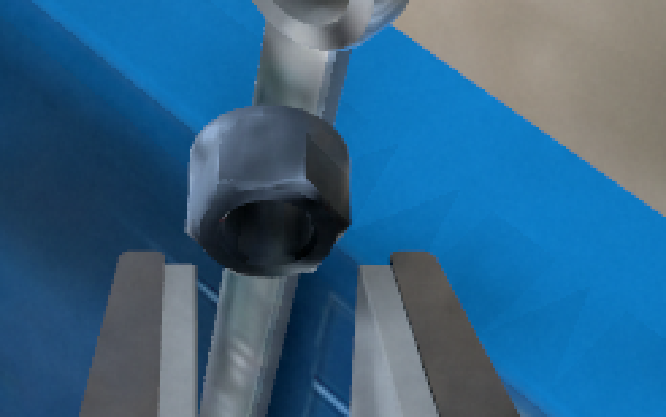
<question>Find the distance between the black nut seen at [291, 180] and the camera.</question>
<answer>11.6 cm</answer>
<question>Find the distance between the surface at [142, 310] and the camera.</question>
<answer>11.7 cm</answer>
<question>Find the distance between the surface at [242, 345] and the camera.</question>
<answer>21.0 cm</answer>
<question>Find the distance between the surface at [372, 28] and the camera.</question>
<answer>14.8 cm</answer>
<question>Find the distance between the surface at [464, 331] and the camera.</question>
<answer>11.6 cm</answer>
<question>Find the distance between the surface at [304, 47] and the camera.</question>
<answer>16.1 cm</answer>
